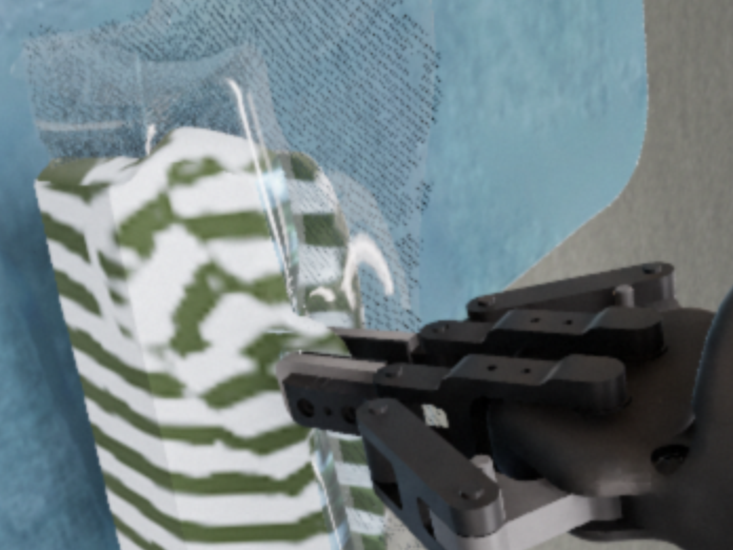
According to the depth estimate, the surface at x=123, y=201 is 11.6 inches from the camera.
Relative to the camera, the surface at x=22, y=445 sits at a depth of 15.0 inches.
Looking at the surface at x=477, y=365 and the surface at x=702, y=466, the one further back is the surface at x=477, y=365.
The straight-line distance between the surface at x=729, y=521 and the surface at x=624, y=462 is 0.9 inches.
